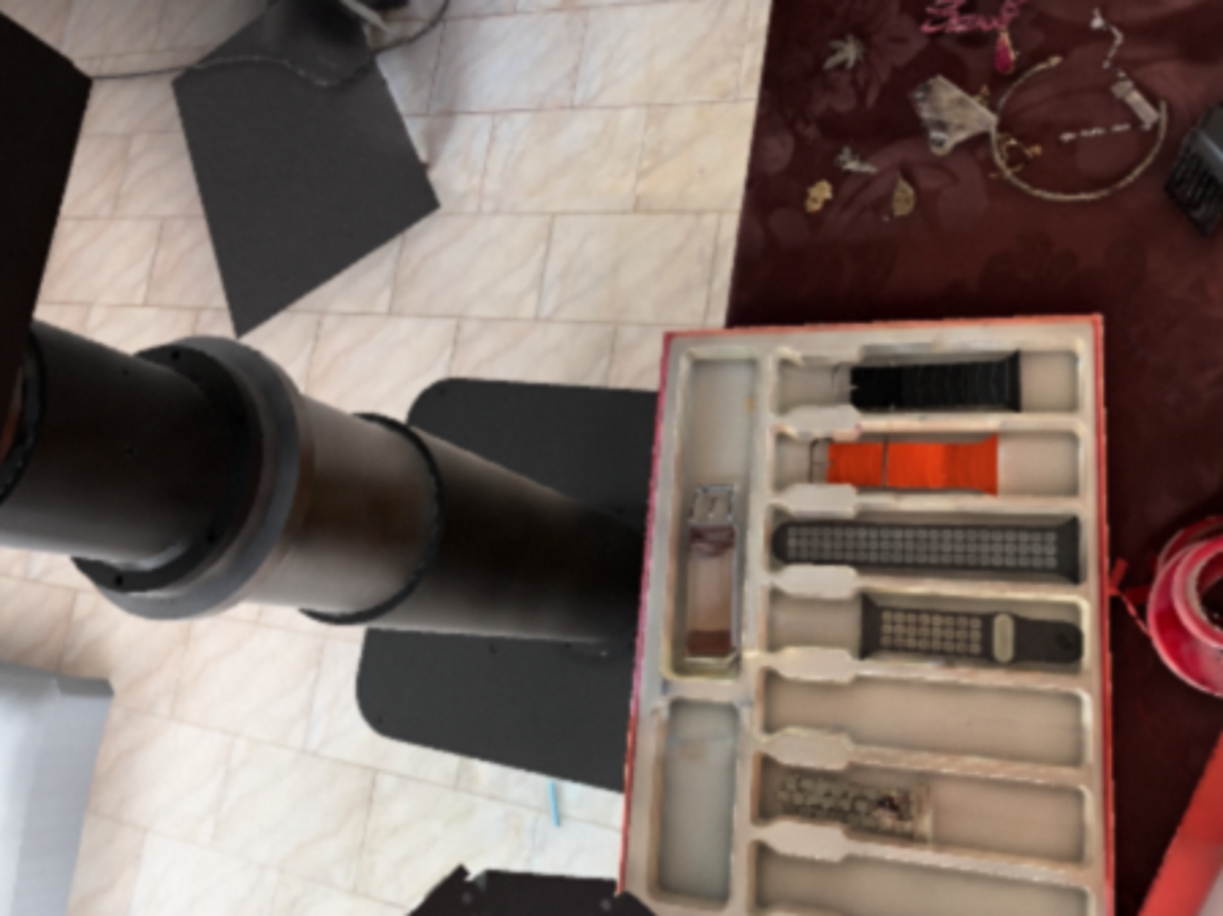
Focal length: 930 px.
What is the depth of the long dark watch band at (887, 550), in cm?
46.2
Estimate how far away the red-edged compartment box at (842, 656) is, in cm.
45.9
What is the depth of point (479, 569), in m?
0.765
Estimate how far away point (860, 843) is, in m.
0.457
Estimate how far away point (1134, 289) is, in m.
0.481
